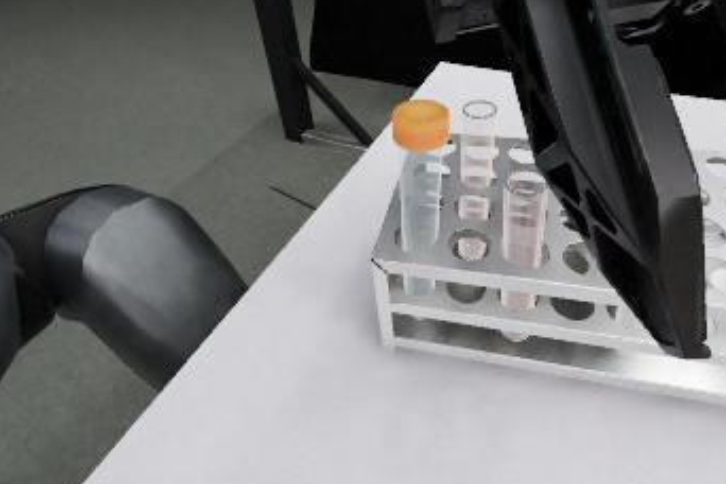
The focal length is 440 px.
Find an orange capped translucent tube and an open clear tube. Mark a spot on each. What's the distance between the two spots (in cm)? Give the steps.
Orange capped translucent tube: pixel (417, 183), depth ≈ 16.8 cm
Open clear tube: pixel (474, 128), depth ≈ 19.5 cm
Difference across the image ≈ 3.7 cm
Depth difference = 19.5 - 16.8 = 2.7 cm
Total distance = √(difference across the image² + depth difference²) = √(3.7² + 2.7²) = 4.6 cm
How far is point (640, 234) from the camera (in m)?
0.07
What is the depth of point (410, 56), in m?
1.46
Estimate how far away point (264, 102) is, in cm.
189.3
